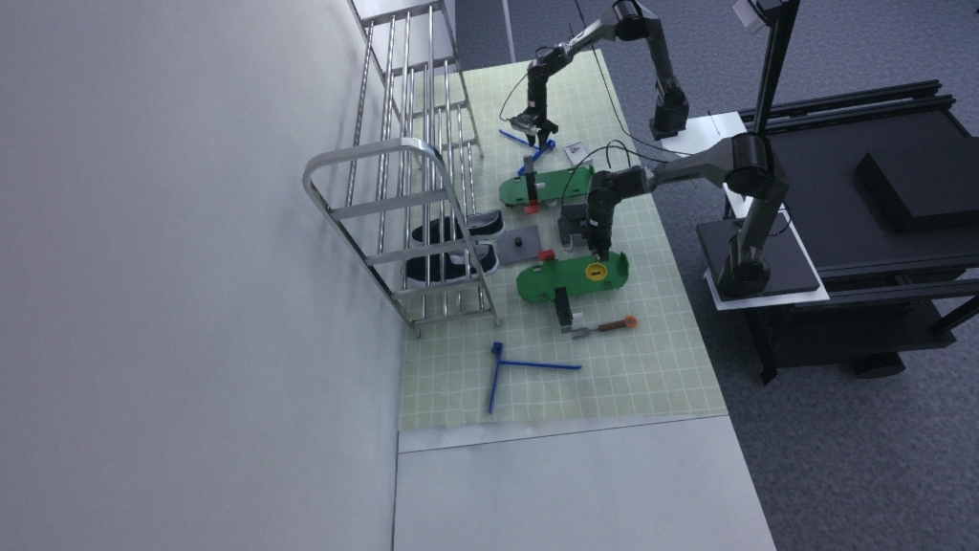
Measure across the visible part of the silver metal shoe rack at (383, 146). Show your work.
True span ~ 79.0 cm
Edges: (376, 15), (409, 327)
Span in pixels = sqrt((409 - 376)**2 + (327 - 15)**2) = 314 px
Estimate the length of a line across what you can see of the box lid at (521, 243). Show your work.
True span ~ 12.2 cm
Edges: (498, 249), (540, 240)
Span in pixels = sqrt((540 - 498)**2 + (249 - 240)**2) = 43 px
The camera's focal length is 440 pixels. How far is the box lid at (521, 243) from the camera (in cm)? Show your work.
Depth = focal length * true span / span in pixels = 440 * 12.2 / 43 = 124.8 cm
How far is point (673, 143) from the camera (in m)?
1.38
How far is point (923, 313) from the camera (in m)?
1.45
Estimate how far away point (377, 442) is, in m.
0.93
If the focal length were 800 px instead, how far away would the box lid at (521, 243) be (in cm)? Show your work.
Depth = focal length * true span / span in pixels = 800 * 12.2 / 43 = 227.0 cm
